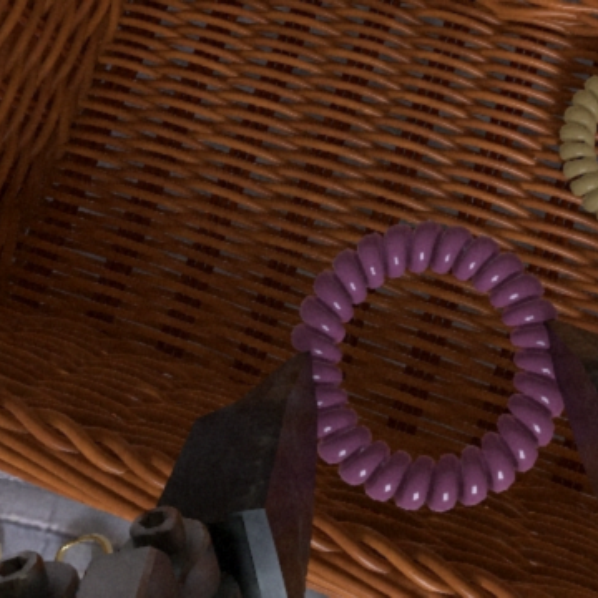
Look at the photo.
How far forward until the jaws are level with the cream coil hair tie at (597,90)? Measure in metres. 0.086 m.
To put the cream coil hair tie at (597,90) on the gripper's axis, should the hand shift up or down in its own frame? Up.
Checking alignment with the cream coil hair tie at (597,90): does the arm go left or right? Right.
